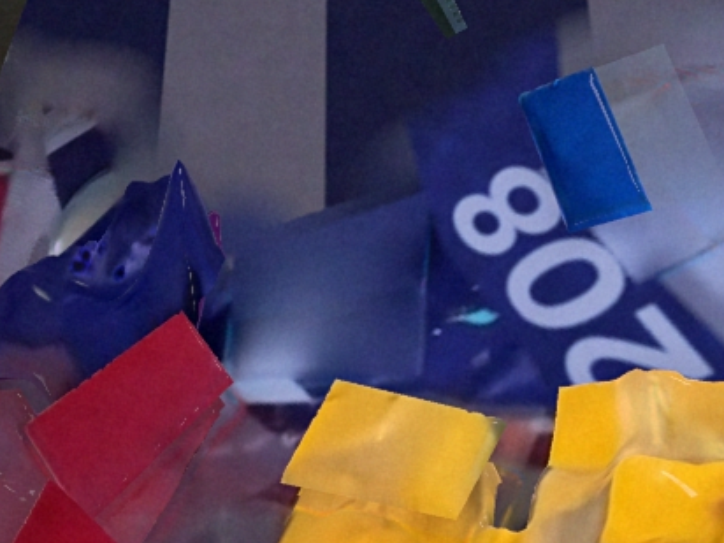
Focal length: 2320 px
Edge to edge, how wide is the blue packet located at (593, 143)? Use inches. Reply in plain English.
Answer:
It's about 1.9 in across.
What's the depth to the blue packet located at (593, 143)? Use inches. Reply in plain English.
Answer:
About 28.2 in.
